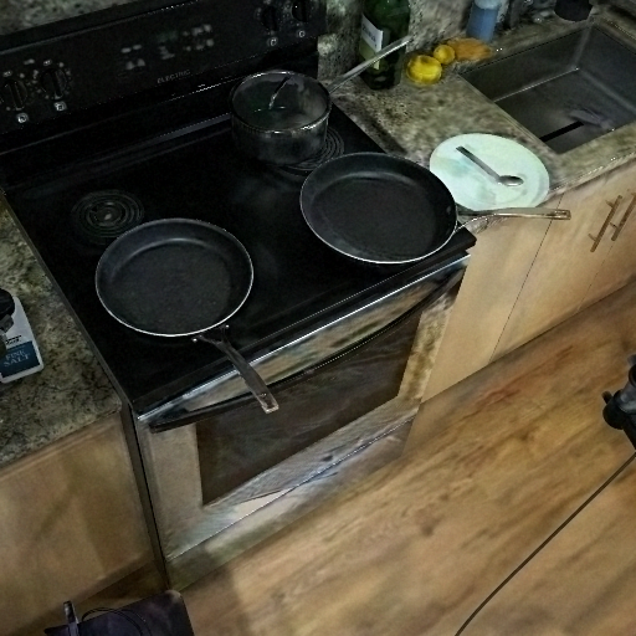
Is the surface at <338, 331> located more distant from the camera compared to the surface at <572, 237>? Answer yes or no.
no
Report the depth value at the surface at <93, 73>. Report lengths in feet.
4.7ft
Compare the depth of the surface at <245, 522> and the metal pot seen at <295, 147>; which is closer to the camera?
the metal pot seen at <295, 147>
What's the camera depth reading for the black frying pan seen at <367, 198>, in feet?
5.2ft
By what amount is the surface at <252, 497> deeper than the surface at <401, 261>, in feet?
1.3ft
